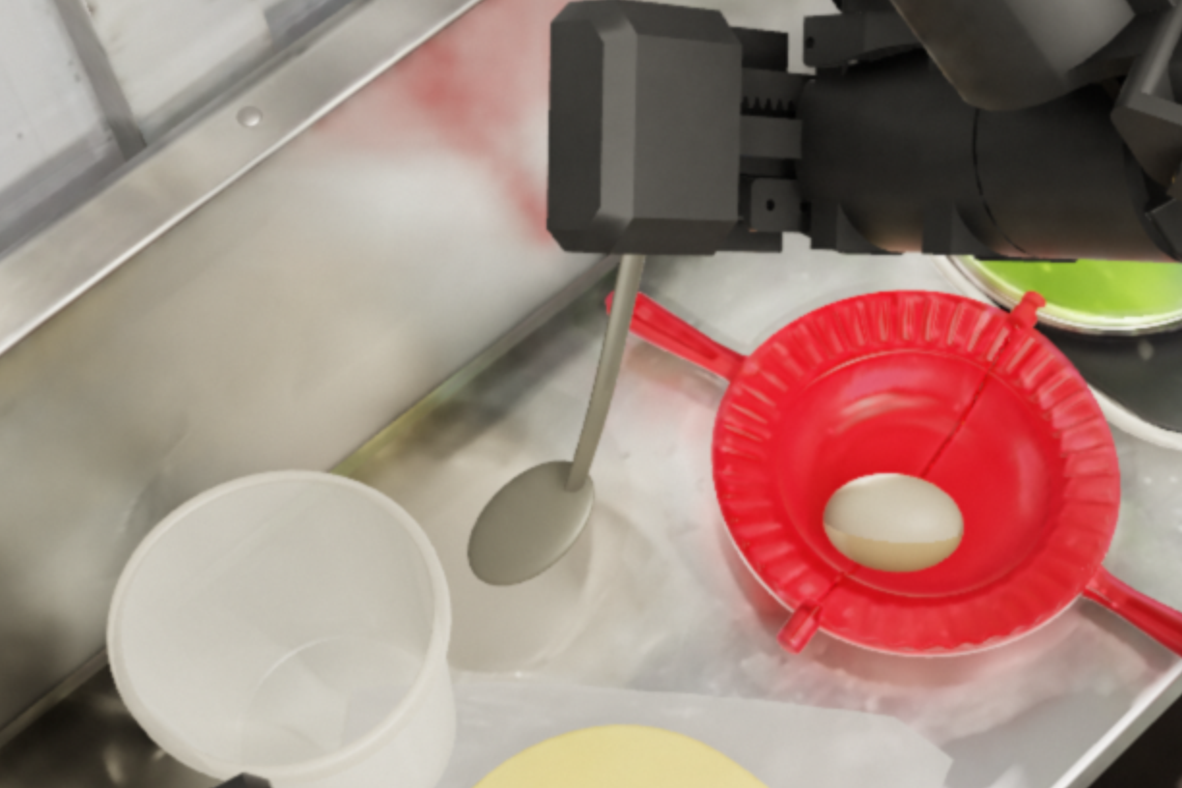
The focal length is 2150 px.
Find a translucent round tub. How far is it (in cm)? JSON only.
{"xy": [277, 647], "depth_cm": 85.0}
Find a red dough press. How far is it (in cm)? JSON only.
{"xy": [802, 404], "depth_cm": 88.9}
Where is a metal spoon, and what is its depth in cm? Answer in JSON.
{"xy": [555, 499], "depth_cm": 70.0}
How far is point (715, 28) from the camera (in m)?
0.533
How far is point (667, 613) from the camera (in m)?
0.867
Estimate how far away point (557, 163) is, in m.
0.528
